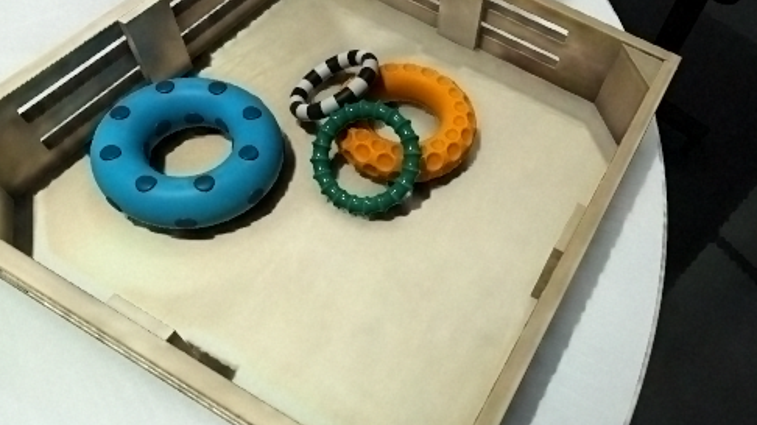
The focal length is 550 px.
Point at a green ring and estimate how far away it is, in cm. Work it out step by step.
Position in the image: (318, 151)
Opposite edges: (341, 207), (390, 108)
Size in pixels = sqrt((390 - 341)**2 + (207 - 108)**2) = 110 px
Actual size ~ 6.0 cm
Depth = focal length * actual size / size in pixels = 550 * 6.0 / 110 = 30.0 cm
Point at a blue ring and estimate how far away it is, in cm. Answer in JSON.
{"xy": [264, 148], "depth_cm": 29.4}
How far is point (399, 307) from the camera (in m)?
0.29
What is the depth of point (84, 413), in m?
0.25
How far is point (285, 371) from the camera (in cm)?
26.4
